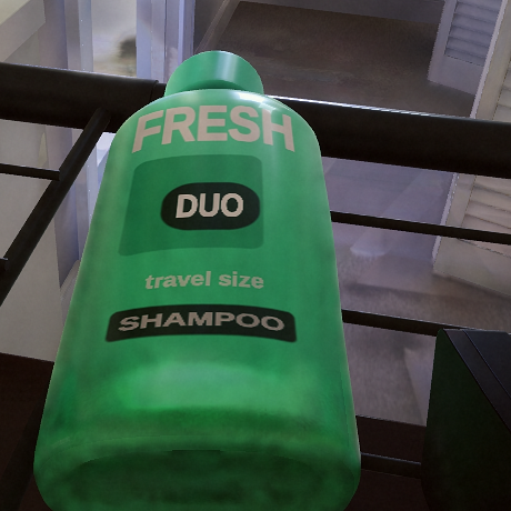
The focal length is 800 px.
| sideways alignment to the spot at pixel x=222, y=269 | 0.6 centimeters to the right |
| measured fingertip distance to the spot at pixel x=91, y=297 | 2.0 centimeters |
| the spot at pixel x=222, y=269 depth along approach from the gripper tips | 1.5 centimeters |
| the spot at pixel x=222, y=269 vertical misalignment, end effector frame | 0.8 centimeters up |
